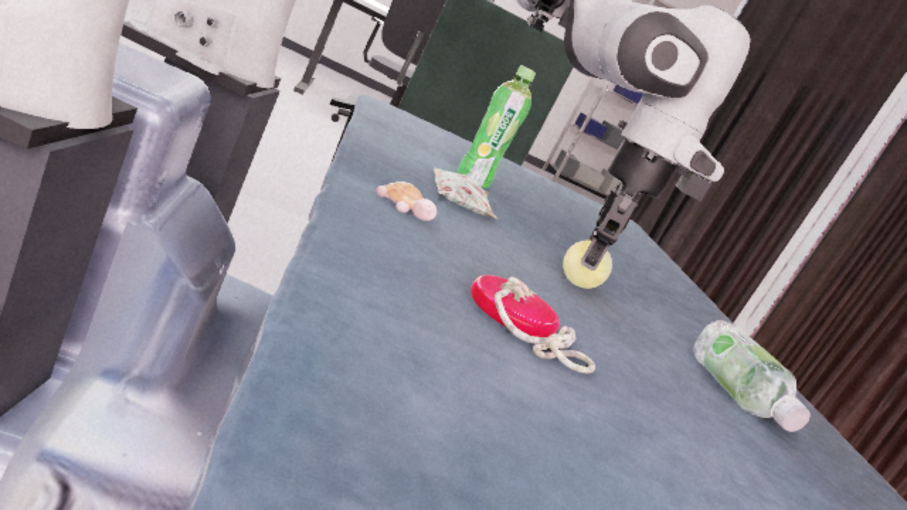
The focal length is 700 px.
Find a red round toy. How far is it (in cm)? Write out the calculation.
Location: (502, 299)
Opposite edges: (479, 277), (592, 371)
Span in pixels = sqrt((592 - 479)^2 + (371 - 277)^2) = 147 px
True span ≈ 14.8 cm
Depth = focal length * true span / span in pixels = 700 * 14.8 / 147 = 70.5 cm
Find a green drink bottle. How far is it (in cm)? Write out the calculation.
Location: (496, 135)
Opposite edges: (482, 122), (512, 138)
Span in pixels = sqrt((512 - 482)^2 + (138 - 122)^2) = 34 px
True span ≈ 5.8 cm
Depth = focal length * true span / span in pixels = 700 * 5.8 / 34 = 119.4 cm
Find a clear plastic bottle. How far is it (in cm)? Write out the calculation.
Location: (768, 386)
Opposite edges: (724, 388), (763, 348)
Span in pixels = sqrt((763 - 724)^2 + (388 - 348)^2) = 56 px
True span ≈ 6.5 cm
Depth = focal length * true span / span in pixels = 700 * 6.5 / 56 = 81.2 cm
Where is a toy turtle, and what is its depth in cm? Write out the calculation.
Location: (420, 207)
Opposite edges: (388, 184), (432, 218)
Span in pixels = sqrt((432 - 388)^2 + (218 - 184)^2) = 56 px
True span ≈ 7.2 cm
Depth = focal length * true span / span in pixels = 700 * 7.2 / 56 = 90.0 cm
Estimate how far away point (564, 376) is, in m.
0.647
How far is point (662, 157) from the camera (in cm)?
86.2
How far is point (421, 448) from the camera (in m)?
0.439
